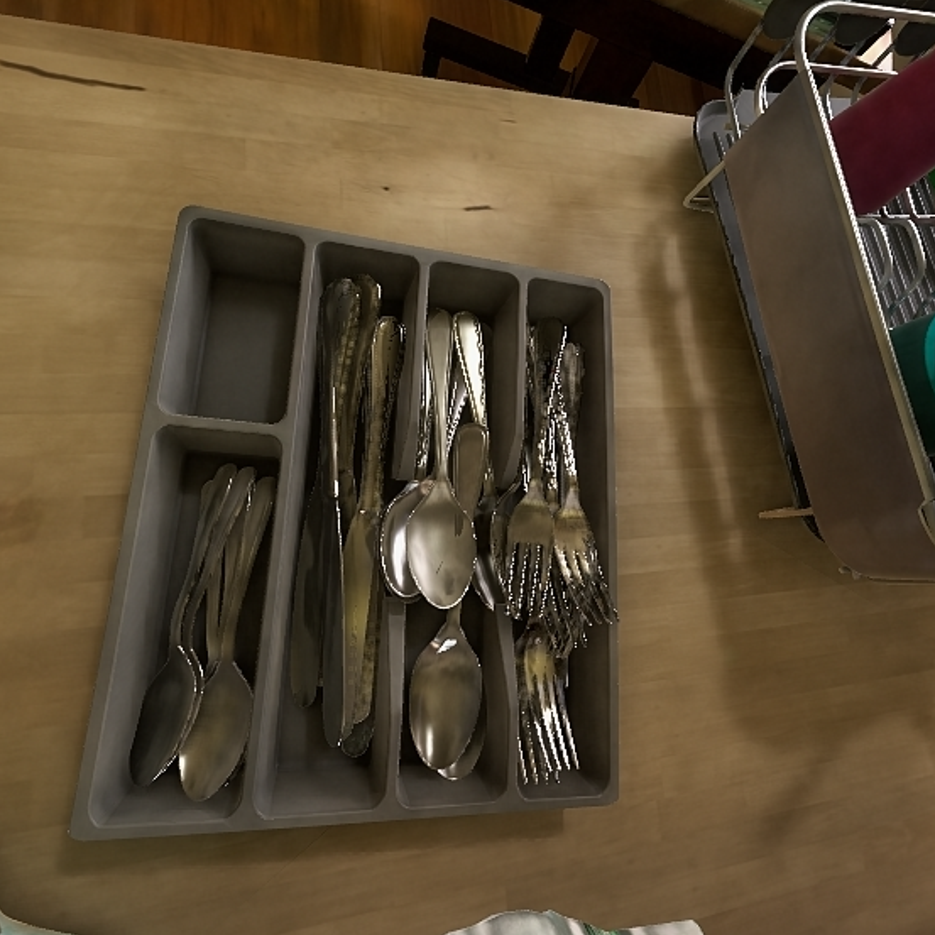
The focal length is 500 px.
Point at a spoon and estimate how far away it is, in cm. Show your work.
Location: (425, 523)
Endpoints: (441, 309), (441, 608)
Span in pixels = 608 - 309 = 299 px
True span ≈ 19.1 cm
Depth = focal length · true span / span in pixels = 500 · 19.1 / 299 = 31.9 cm
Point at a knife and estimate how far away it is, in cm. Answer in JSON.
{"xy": [305, 629], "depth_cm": 28.1}
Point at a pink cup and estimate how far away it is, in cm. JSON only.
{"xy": [930, 95], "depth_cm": 30.7}
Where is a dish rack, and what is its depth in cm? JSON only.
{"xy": [841, 435], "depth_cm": 29.2}
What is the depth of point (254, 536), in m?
0.276
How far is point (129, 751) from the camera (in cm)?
25.0
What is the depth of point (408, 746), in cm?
28.9
